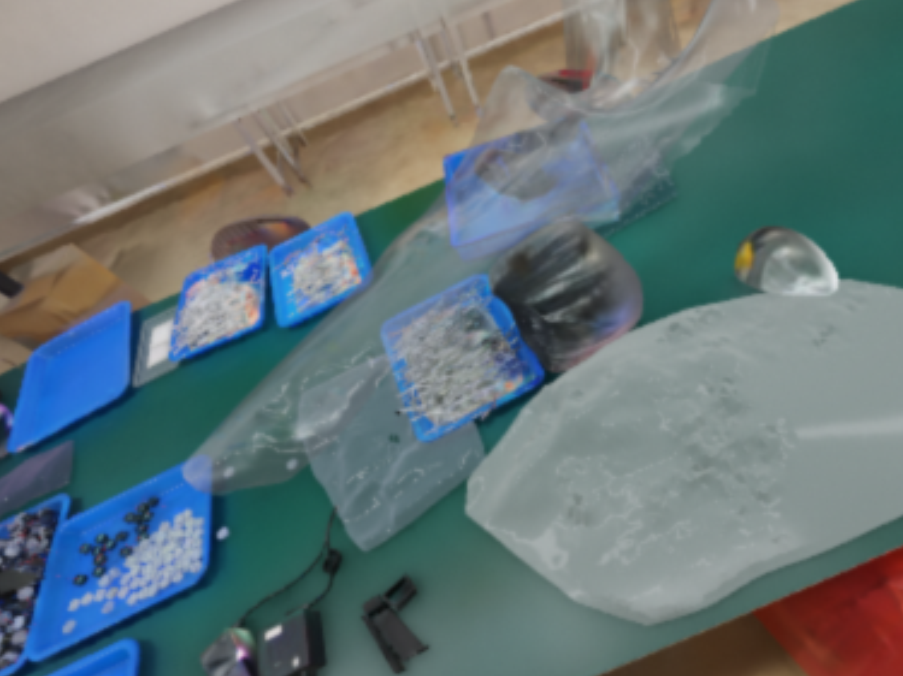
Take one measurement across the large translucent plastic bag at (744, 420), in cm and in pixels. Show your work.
Real size ≈ 41.7 cm
Edge pixels: (692, 308), (808, 557)
Size in pixels = √((808 − 692)² + (557 − 308)²) = 275 px
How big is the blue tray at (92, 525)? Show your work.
Real size ≈ 33.0 cm
Edge pixels: (41, 596), (211, 511)
Size in pixels = √((211 − 41)² + (596 − 511)²) = 190 px
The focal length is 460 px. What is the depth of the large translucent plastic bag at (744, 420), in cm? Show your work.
Depth = focal length × real size ÷ size in pixels = 460 × 41.7 ÷ 275 = 69.8 cm
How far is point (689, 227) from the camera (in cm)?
99.4
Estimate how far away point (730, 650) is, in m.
1.164
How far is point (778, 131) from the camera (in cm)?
109.8
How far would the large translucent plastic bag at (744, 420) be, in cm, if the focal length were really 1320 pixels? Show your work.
Depth = focal length × real size ÷ size in pixels = 1320 × 41.7 ÷ 275 = 200.2 cm
